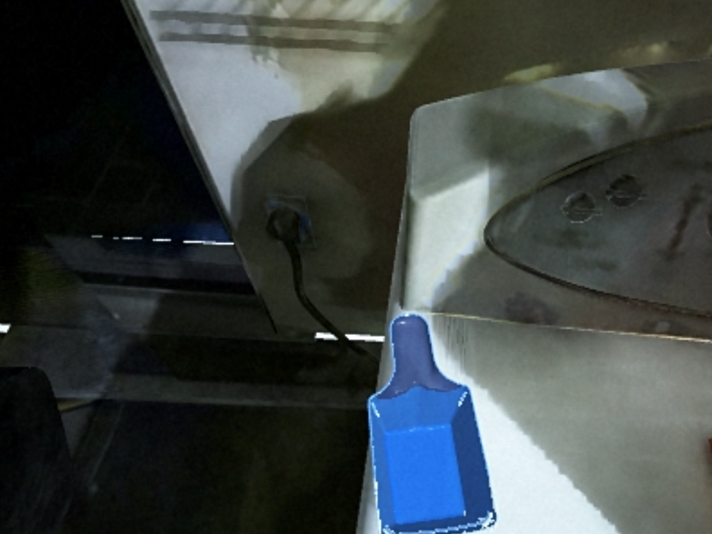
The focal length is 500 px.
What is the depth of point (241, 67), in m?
0.606
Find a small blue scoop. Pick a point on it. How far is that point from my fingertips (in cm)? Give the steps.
Where the fingertips would meet: pixel (394, 374), depth ≈ 7.7 cm
Small blue scoop: pixel (439, 504), depth ≈ 29.7 cm
Ahead = object depth - fingertip depth = 29.7 - 7.7 = 22.0 cm
Right of the fingertips ≈ 2.1 cm
Down from the fingertips ≈ 12.7 cm
Distance = sqrt(ahead^2 + right^2 + down^2) = sqrt(22.0^2 + 2.1^2 + 12.7^2) = 25.5 cm
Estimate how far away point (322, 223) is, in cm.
87.1
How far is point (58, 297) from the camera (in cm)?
129.6
